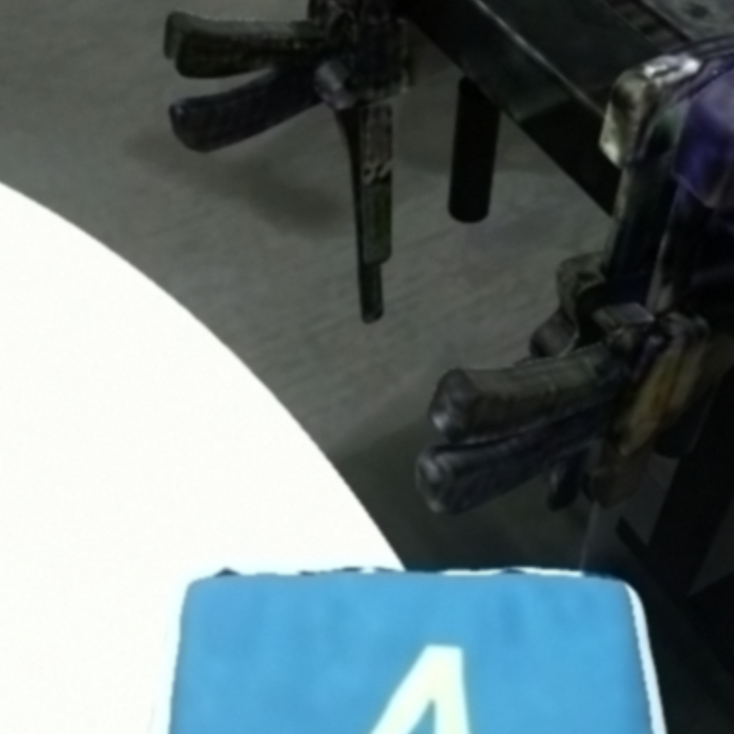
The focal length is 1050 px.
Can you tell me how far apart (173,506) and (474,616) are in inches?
6.70

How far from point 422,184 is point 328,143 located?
168 mm

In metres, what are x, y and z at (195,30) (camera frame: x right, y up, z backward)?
(-0.074, 0.146, -0.458)

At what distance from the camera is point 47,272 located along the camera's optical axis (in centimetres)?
38.7

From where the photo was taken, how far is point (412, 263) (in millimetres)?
1420

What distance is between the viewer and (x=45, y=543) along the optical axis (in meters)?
0.316

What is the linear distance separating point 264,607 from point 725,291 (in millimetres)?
230

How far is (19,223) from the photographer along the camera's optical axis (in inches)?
15.92

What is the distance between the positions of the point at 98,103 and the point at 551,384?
1.450 m

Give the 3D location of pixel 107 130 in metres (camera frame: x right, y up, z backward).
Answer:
(-0.395, 0.361, -1.610)

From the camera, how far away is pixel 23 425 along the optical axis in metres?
0.344

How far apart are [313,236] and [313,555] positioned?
116.9cm

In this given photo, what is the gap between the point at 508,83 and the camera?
1.367ft

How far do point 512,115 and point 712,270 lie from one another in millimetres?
118

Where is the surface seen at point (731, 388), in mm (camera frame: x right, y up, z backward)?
(270, -16, -772)

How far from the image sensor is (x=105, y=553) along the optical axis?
0.313 metres

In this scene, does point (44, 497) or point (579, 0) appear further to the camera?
point (579, 0)

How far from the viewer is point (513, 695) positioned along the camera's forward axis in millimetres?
162

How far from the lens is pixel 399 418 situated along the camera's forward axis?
125.4cm
